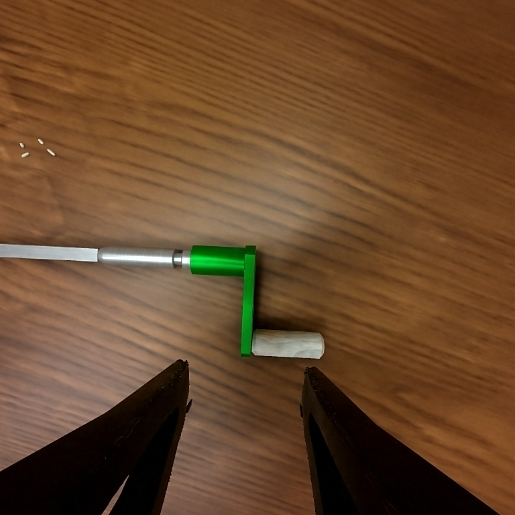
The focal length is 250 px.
By how much, and which way, is the crank at (209, 259) off to the side of the gripper (mm)? Something like 24 mm left.
From fingertips to point (206, 329), what's the distance (mm)? The gap is 75 mm.
How much do the fingers need to go left or right to get in line with point (455, 251) (mm)? It comes to 131 mm right.
Side offset from my fingertips to point (194, 226) (mm)? That's 38 mm left.
How far forward of the tool tip is the crank at (209, 259), along the tool axis (mm)? It's 62 mm.
how far do I still have to push forward to be even with point (455, 251)
Answer in mm. Point (455, 251) is 87 mm ahead.
